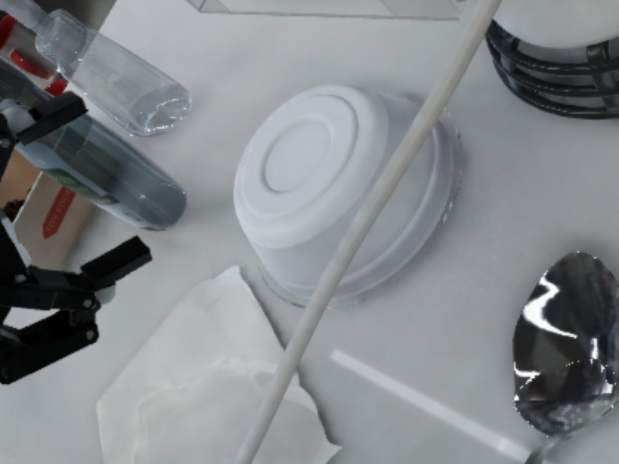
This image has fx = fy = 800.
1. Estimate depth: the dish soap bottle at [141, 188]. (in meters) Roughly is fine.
0.56
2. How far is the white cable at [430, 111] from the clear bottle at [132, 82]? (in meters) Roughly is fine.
0.37
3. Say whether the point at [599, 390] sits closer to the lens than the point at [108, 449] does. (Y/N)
Y.
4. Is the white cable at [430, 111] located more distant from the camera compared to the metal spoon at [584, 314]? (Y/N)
N.
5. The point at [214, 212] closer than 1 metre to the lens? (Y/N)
Y.
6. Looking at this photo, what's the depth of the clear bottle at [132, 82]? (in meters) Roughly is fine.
0.62
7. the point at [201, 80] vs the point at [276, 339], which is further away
point at [201, 80]
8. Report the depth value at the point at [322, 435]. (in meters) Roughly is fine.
0.43
